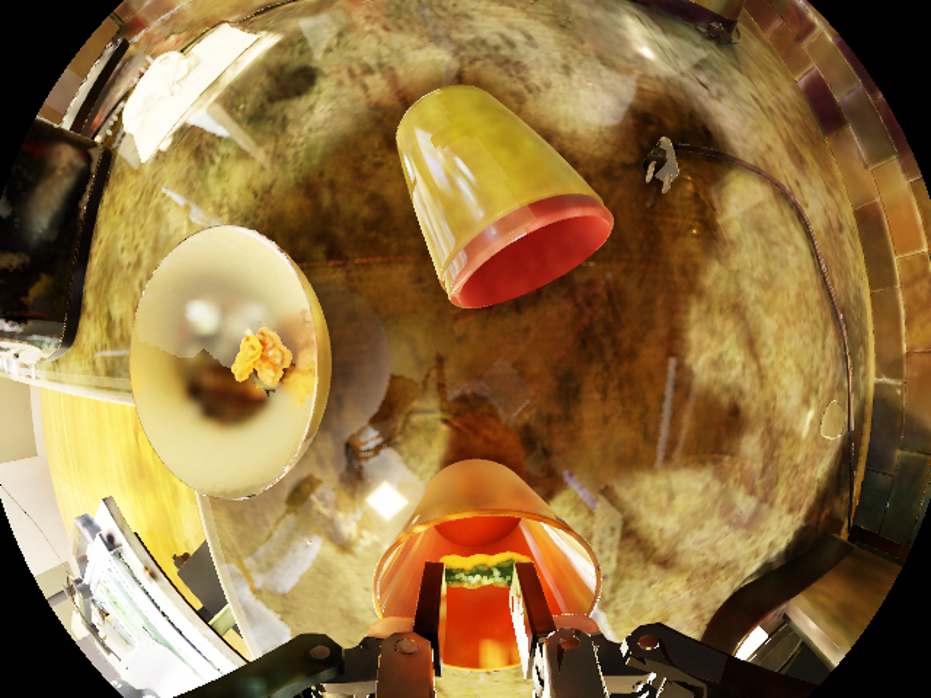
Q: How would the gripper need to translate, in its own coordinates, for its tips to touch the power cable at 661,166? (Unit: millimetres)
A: 117 millimeters right, 199 millimeters up, 59 millimeters forward
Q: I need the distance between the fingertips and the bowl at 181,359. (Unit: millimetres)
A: 190 millimeters
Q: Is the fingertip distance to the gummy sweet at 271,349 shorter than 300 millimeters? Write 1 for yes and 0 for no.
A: 1
